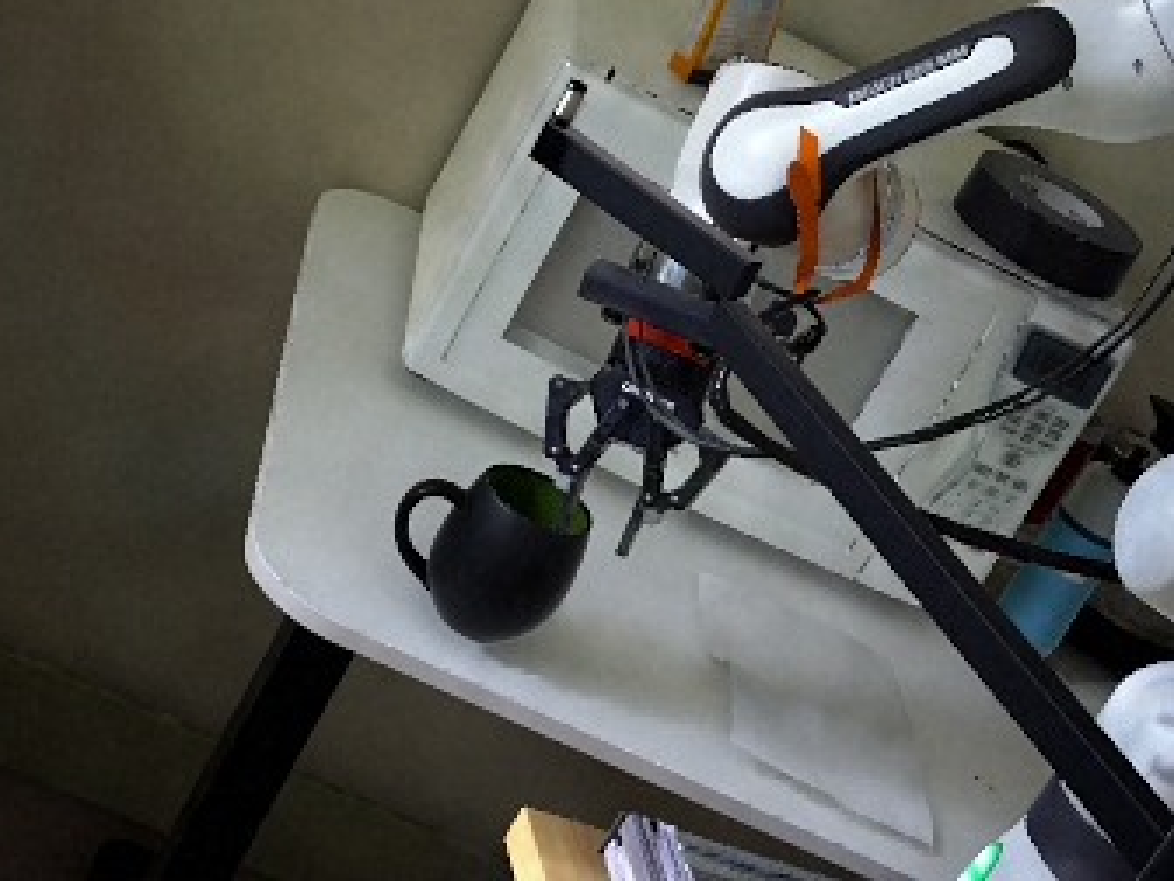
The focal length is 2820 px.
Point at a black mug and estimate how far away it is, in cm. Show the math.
Position in the image: (508, 508)
Endpoints: (465, 489), (551, 618)
Apparent span = sqrt((551 - 465)**2 + (618 - 489)**2) = 155 px
Physical span ~ 11.0 cm
Distance = focal length * physical span / apparent span = 2820 * 11.0 / 155 = 200.1 cm
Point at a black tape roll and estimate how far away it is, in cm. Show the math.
Position in the image: (1004, 190)
Endpoints: (968, 177), (1128, 273)
Apparent span = sqrt((1128 - 968)**2 + (273 - 177)**2) = 187 px
Physical span ~ 15.5 cm
Distance = focal length * physical span / apparent span = 2820 * 15.5 / 187 = 233.7 cm
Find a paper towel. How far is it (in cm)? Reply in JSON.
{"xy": [826, 732], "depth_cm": 215.3}
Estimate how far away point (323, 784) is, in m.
2.949
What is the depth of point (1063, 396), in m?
2.317
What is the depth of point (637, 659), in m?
2.119
